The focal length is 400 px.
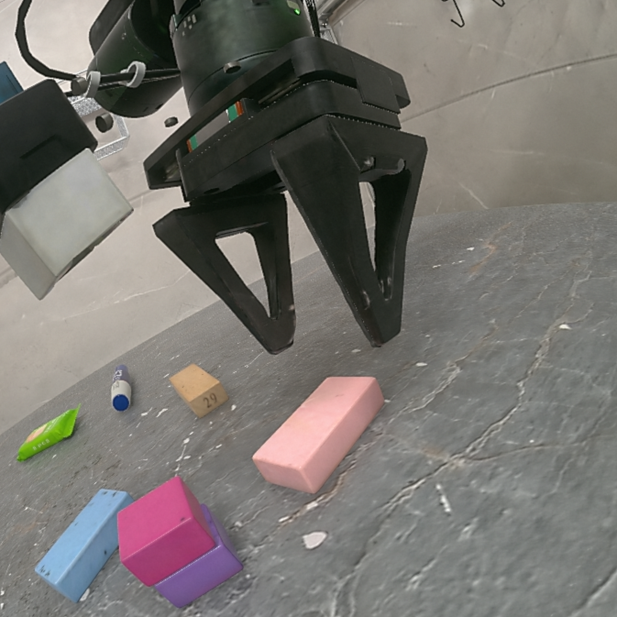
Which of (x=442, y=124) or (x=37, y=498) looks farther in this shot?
(x=442, y=124)

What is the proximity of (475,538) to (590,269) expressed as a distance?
8.49 inches

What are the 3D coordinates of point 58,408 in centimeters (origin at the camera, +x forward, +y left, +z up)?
(45.8, 34.7, -12.3)

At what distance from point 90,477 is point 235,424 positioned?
12.1cm

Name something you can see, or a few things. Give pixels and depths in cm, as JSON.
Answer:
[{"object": "blue wood block", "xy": [68, 569], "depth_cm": 12.3}, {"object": "pink wood block", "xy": [306, 467], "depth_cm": 13.7}, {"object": "natural wood block", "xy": [207, 393], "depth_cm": 24.9}, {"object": "magenta wood cube", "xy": [169, 530], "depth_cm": 10.4}, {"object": "purple wood block", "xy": [209, 575], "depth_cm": 10.9}]

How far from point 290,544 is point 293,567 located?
0.44 inches

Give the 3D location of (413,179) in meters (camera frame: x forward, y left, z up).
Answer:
(0.141, -0.038, 0.050)

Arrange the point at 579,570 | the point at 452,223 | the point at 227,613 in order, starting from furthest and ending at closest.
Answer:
1. the point at 452,223
2. the point at 227,613
3. the point at 579,570

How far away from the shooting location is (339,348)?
26.3 centimetres

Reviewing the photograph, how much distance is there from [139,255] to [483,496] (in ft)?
2.110

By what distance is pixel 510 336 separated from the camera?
0.618 feet

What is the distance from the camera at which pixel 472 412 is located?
0.482 ft

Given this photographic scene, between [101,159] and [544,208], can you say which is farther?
[101,159]

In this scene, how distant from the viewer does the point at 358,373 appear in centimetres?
22.0

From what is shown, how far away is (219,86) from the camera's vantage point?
4.94 inches

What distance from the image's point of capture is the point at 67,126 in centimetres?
7.9

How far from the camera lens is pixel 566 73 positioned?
0.380 m

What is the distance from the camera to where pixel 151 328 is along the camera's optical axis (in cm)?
63.7
